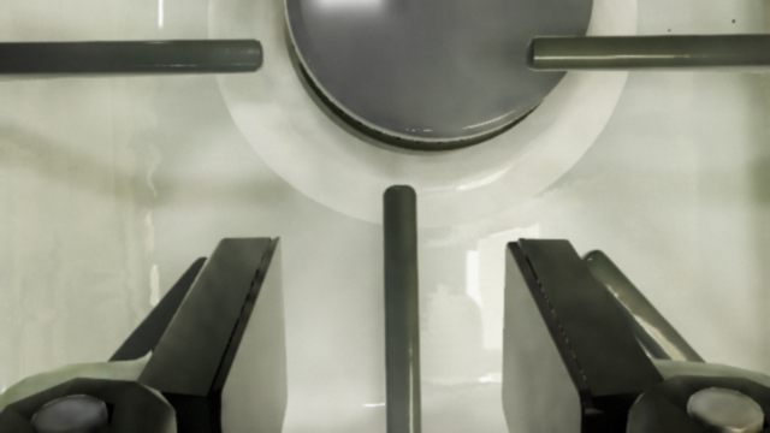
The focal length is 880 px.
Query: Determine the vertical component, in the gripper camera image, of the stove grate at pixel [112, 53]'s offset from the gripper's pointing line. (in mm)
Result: Up: 22 mm
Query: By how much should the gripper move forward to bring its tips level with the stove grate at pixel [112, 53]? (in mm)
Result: 66 mm
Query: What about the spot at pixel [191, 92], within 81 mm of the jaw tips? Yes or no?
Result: No
